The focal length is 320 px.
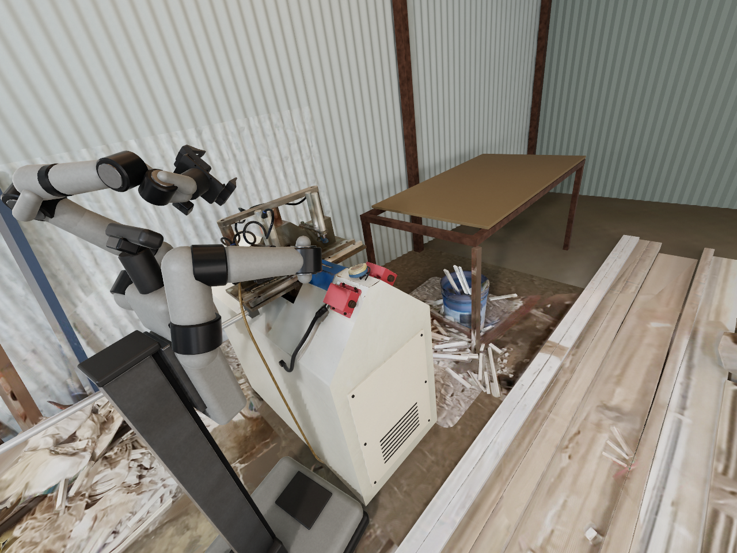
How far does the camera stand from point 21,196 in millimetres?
644

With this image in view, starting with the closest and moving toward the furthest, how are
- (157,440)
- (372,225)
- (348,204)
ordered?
(157,440)
(348,204)
(372,225)

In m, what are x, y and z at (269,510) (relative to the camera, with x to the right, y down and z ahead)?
(-0.410, 0.971, 1.351)

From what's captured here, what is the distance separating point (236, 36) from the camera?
6.591ft

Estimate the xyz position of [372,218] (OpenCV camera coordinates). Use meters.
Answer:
(0.026, -0.408, 2.267)

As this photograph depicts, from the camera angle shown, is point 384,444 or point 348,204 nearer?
point 384,444

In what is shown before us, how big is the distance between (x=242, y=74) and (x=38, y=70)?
980 mm

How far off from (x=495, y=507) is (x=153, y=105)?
265.7cm

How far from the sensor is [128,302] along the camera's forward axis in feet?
2.635

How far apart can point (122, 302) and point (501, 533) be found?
5.005 feet

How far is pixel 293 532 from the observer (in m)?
1.268

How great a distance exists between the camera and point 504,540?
4.050 ft

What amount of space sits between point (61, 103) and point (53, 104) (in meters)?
0.034

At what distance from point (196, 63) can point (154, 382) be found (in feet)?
6.525

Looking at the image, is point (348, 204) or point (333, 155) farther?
point (348, 204)

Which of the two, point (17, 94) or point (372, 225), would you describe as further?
point (372, 225)

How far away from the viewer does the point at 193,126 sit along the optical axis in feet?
6.590

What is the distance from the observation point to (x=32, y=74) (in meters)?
1.564

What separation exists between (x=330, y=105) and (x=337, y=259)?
1.663 meters

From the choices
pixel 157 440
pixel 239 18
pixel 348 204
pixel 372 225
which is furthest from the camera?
pixel 372 225

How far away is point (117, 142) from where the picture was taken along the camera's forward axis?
71.61 inches

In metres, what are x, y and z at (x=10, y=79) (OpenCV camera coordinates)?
(-1.686, -0.927, 1.528)

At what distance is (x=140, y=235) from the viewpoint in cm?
63.0
